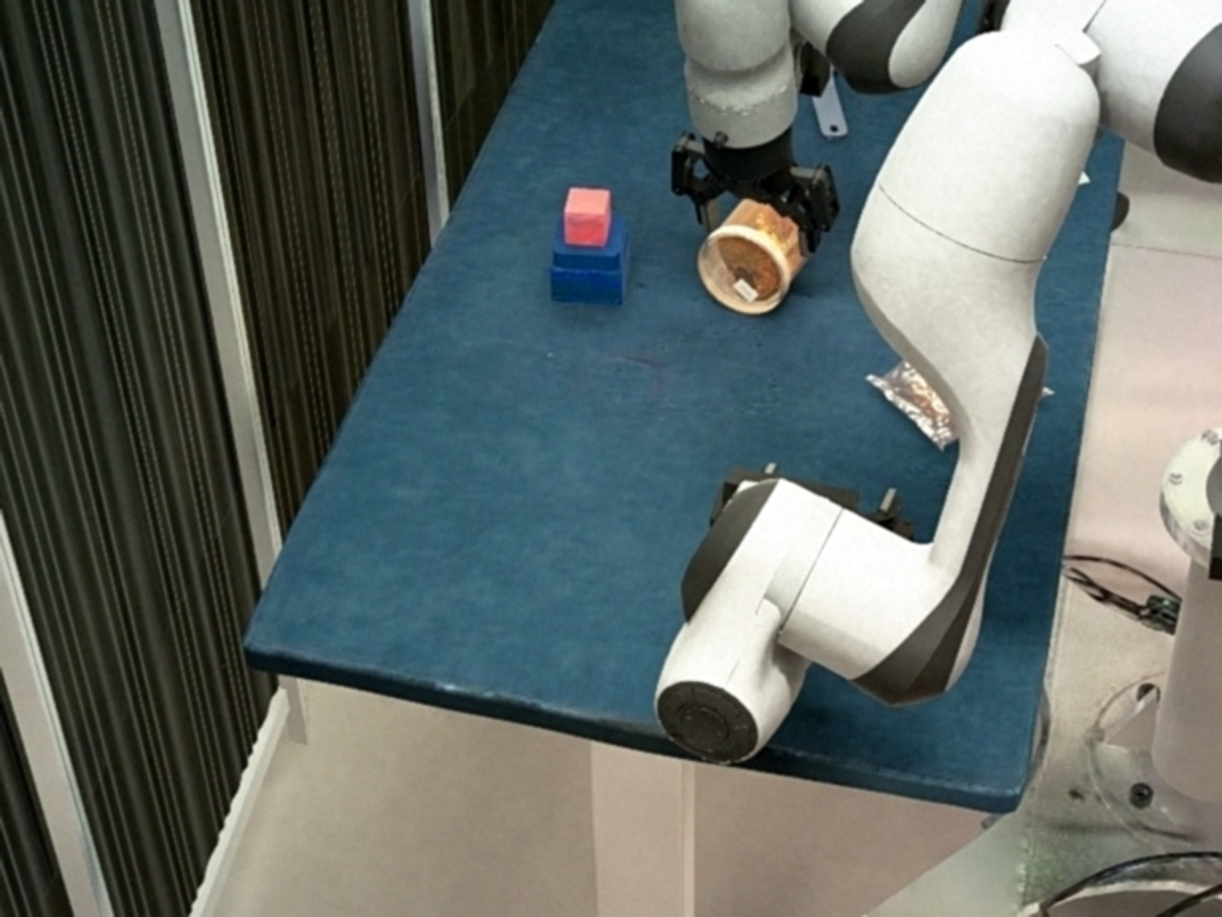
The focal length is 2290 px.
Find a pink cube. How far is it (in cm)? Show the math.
Position in the image: (594, 228)
Endpoints: (585, 245), (589, 189)
Span in the image = √((589 − 585)² + (245 − 189)²) = 56 px
True span ≈ 4.9 cm
Depth = focal length × true span / span in the image = 2290 × 4.9 / 56 = 200.4 cm
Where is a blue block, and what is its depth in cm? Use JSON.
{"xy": [610, 268], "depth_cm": 202.6}
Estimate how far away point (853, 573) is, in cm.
142.5
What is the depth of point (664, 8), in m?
2.409
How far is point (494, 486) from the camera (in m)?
1.882
